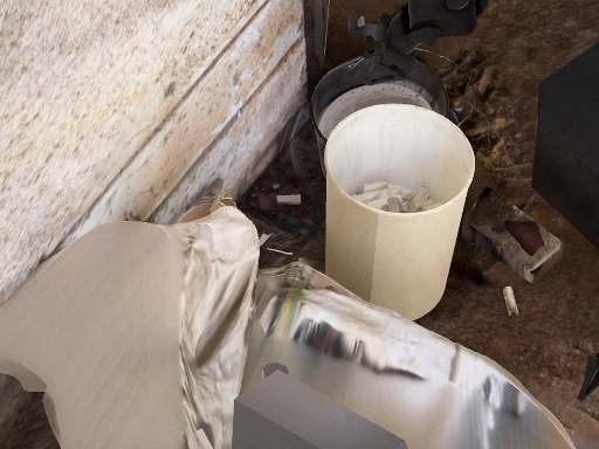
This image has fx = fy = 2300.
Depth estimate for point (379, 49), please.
about 4.00 m
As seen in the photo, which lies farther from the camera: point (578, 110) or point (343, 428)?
point (578, 110)
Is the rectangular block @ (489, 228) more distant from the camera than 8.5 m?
nope
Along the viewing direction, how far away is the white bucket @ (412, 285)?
about 4.06 m
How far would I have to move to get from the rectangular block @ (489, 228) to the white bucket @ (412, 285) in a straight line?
about 0.24 m
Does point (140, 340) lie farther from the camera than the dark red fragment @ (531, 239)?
nope
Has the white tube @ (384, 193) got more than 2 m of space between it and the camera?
yep
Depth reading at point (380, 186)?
about 4.16 m
